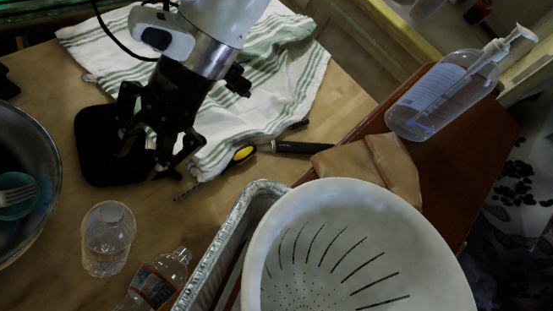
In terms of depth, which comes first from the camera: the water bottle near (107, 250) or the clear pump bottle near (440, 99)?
The water bottle is nearer.
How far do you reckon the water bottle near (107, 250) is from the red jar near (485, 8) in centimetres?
149.1cm or so.
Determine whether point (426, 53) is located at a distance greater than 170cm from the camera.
no
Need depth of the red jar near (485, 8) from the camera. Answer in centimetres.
The camera is 142.1cm from the red jar near (485, 8).
